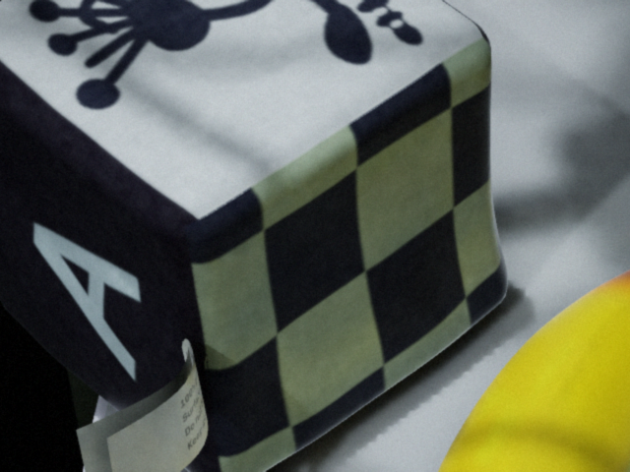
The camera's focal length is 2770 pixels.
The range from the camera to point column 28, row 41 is 538 mm.
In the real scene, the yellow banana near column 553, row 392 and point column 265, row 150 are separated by 73 mm, point to point.
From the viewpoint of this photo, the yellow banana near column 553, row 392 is 529 mm away.
